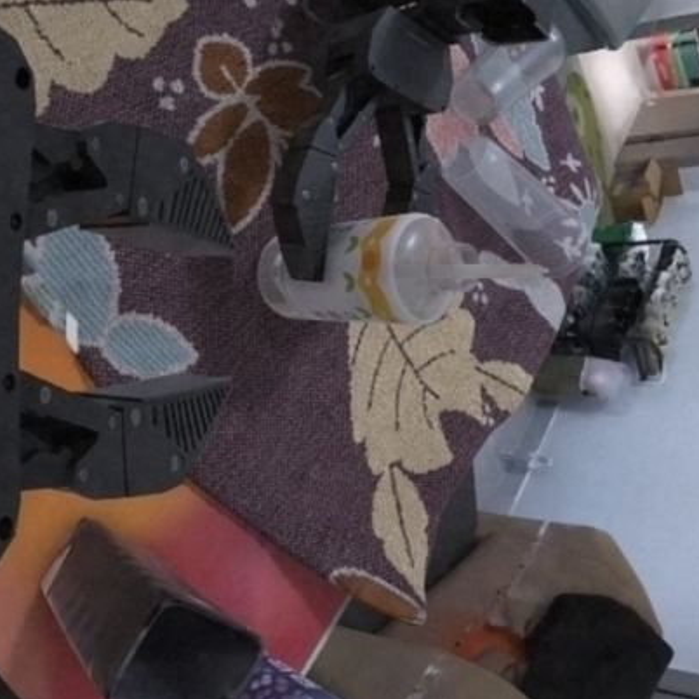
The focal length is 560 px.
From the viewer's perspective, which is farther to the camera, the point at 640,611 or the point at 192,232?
the point at 640,611

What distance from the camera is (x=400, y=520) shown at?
1.530ft

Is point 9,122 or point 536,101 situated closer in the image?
point 9,122

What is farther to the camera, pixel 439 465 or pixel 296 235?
pixel 439 465

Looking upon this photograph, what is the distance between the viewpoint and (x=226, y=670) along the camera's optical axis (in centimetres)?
25.2

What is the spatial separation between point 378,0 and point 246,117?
0.143m

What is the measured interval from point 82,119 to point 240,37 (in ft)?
0.449

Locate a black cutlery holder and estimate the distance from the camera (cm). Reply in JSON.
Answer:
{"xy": [173, 685], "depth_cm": 25.9}

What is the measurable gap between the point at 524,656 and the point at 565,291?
1.878 feet

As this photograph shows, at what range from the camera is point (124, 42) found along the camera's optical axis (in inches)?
11.71

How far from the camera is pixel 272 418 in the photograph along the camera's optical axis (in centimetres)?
39.4

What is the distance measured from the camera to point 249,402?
1.247 feet

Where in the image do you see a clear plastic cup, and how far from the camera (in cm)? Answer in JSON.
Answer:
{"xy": [515, 193], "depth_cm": 50.8}

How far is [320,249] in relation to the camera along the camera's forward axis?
12.74 inches

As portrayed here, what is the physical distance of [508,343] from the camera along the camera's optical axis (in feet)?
1.910

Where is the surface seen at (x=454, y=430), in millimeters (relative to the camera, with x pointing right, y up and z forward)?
(97, -76, 512)

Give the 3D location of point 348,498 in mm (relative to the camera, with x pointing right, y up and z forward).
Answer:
(-2, -120, 445)

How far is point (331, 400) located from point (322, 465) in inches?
1.97

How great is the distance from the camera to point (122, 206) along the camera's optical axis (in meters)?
0.129
